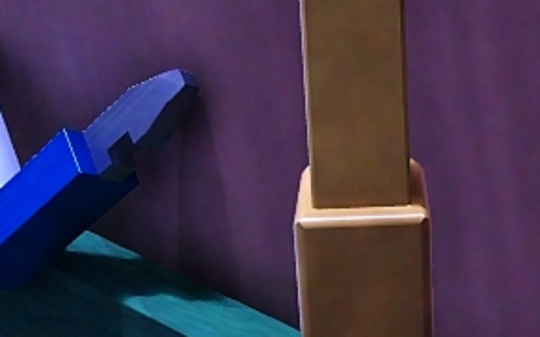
> Would the blue block near 36,205 be more than 0.26 m from the camera in this shot?
No
> Please compare the surface at 375,19 and the surface at 4,190 and say which is nearer to the camera.
The surface at 375,19
> Tell me if the surface at 462,148 is nearer to the camera than 0.07 m.
No
> If I'm looking through this camera, how far away is the surface at 514,313? (in m) A rough figure will do.
About 0.14 m
> From where this photo was taken, how far away is the surface at 390,32? (in m) A rough figure will do.
About 0.09 m
